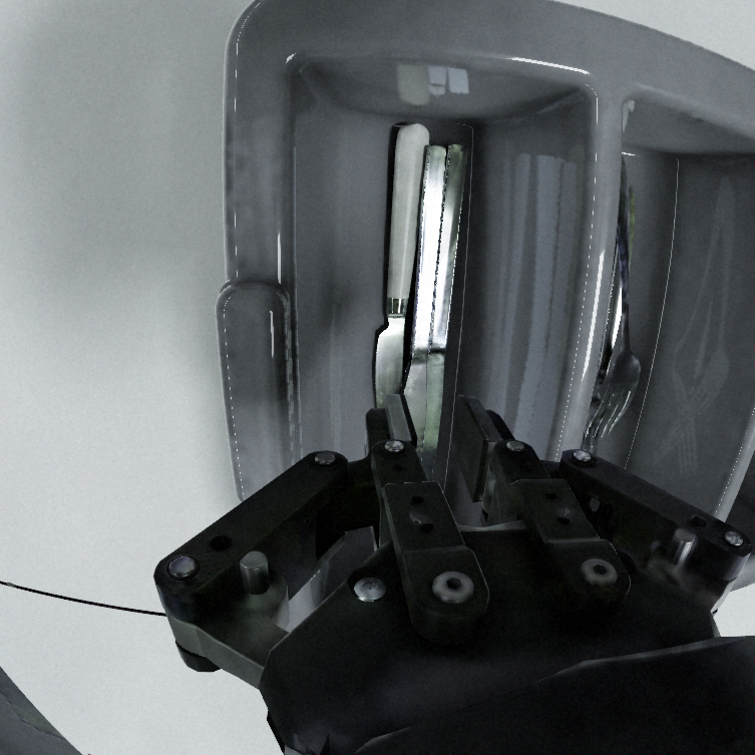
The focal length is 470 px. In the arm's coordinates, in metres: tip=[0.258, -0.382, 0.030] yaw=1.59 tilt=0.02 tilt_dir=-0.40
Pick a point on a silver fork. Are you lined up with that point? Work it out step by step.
Silver fork: pixel (627, 368)
Spot straight below the gripper: (402, 340)
Error right in the picture ≈ 0.134 m
Error up in the picture ≈ -0.005 m
Picture right, in the arm's axes = (cos(yaw), sin(yaw)) = (cos(1.59), sin(1.59)) = (-0.019, 1.000)
Picture up, in the arm's axes = (-sin(yaw), cos(yaw)) = (-1.000, -0.019)
Move = error right × picture right + error up × picture up = 0.134 × (-0.019, 1.000) + (-0.005) × (-1.000, -0.019) = (0.002, 0.134) m
Goal = tip + move = (0.258, -0.382) + (0.002, 0.134) = (0.260, -0.248) m
Length of the move = √(0.002² + 0.134²) = 0.134 m
Lined up (within 0.02 m)? 0.134 ≥ 0.02, so no
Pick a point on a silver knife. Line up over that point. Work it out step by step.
Silver knife: pixel (435, 167)
Spot straight below the gripper: (402, 340)
Error right in the picture ≈ 0.010 m
Error up in the picture ≈ 0.096 m
Picture right, in the arm's axes = (cos(yaw), sin(yaw)) = (cos(1.59), sin(1.59)) = (-0.019, 1.000)
Picture up, in the arm's axes = (-sin(yaw), cos(yaw)) = (-1.000, -0.019)
Move = error right × picture right + error up × picture up = 0.010 × (-0.019, 1.000) + 0.096 × (-1.000, -0.019) = (-0.096, 0.008) m
Goal = tip + move = (0.258, -0.382) + (-0.096, 0.008) = (0.162, -0.374) m
Length of the move = √((-0.096)² + 0.008²) = 0.096 m
Lined up already (within 0.02 m)? 0.096 ≥ 0.02, so no
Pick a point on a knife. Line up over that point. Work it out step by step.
Knife: pixel (410, 139)
Spot straight below the gripper: (402, 340)
Error right in the picture ≈ -0.003 m
Error up in the picture ≈ 0.109 m
Picture right, in the arm's axes = (cos(yaw), sin(yaw)) = (cos(1.59), sin(1.59)) = (-0.019, 1.000)
Picture up, in the arm's axes = (-sin(yaw), cos(yaw)) = (-1.000, -0.019)
Move = error right × picture right + error up × picture up = -0.003 × (-0.019, 1.000) + 0.109 × (-1.000, -0.019) = (-0.109, -0.005) m
Goal = tip + move = (0.258, -0.382) + (-0.109, -0.005) = (0.149, -0.387) m
Length of the move = √((-0.109)² + (-0.005)²) = 0.109 m
Lined up already (within 0.02 m)? 0.109 ≥ 0.02, so no
